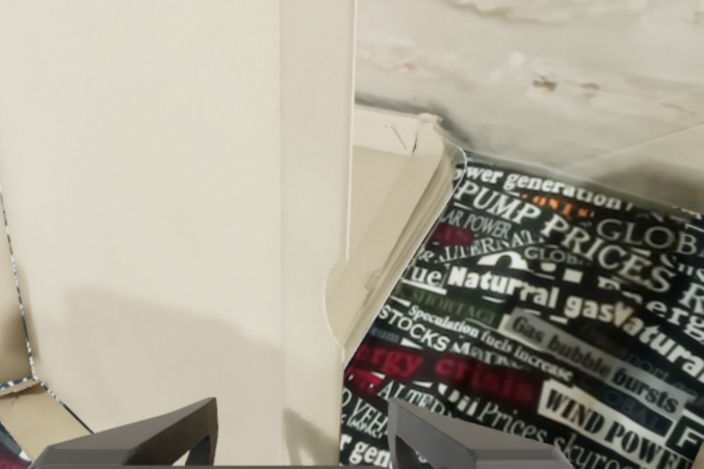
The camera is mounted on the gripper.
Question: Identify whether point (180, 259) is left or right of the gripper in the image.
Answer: left

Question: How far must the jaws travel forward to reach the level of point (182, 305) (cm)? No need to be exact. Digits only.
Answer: 7

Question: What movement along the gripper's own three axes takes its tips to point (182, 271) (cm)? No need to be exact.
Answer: left by 6, up by 3, forward by 7

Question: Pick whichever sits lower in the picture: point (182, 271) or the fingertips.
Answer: the fingertips

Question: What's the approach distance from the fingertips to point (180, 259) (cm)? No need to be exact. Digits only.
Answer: 7

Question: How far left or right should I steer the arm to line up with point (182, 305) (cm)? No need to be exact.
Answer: left by 6

